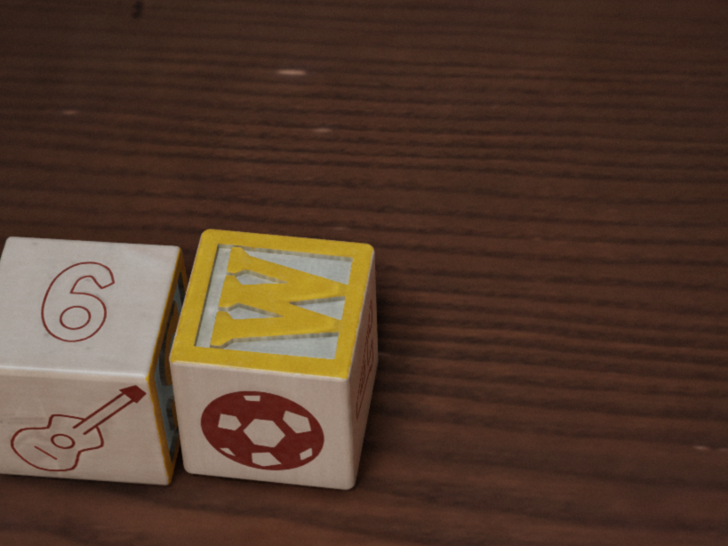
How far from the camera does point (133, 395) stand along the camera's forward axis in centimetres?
38.0

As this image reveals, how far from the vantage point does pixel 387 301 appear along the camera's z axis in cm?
42.4

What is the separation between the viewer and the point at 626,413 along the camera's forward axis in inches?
15.90

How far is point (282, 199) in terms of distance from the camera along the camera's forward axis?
0.44 meters

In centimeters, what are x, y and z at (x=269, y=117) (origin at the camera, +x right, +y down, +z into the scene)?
(-1.8, -3.0, 45.8)

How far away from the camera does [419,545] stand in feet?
1.27

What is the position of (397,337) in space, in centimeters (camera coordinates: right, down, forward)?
(0.6, 1.1, 41.8)

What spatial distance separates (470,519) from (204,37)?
13.1cm

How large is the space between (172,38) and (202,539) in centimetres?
12.4

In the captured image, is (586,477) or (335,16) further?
(335,16)

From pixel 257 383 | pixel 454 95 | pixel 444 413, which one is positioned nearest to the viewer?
pixel 257 383

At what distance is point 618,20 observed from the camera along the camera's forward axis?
1.544ft

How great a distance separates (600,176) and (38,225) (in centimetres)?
10.6

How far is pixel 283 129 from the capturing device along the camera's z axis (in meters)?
0.46

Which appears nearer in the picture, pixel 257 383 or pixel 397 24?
pixel 257 383

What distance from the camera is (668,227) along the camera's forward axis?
432mm

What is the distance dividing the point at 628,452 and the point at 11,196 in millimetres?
130
